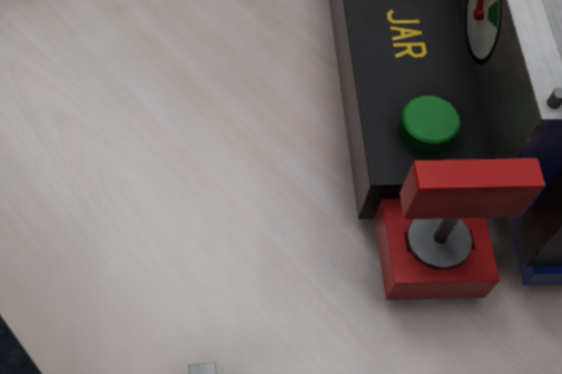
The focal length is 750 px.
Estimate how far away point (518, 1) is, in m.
0.297
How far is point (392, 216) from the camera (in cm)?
31.5
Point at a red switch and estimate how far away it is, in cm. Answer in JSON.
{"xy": [504, 194], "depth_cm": 26.2}
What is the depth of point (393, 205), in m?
0.318
